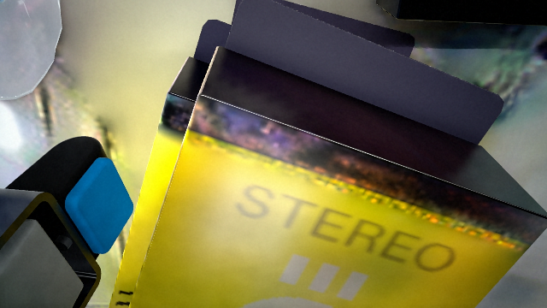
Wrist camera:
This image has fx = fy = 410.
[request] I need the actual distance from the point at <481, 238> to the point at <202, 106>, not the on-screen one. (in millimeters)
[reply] ~108 millimetres
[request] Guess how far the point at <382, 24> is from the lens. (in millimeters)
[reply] ~275 millimetres
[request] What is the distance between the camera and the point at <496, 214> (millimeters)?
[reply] ~142 millimetres
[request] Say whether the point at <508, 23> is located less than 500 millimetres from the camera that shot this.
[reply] yes
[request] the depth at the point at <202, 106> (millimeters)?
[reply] ~121 millimetres
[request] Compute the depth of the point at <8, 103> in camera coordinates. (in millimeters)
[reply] ~297 millimetres
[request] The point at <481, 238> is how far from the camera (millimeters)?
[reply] ~147 millimetres
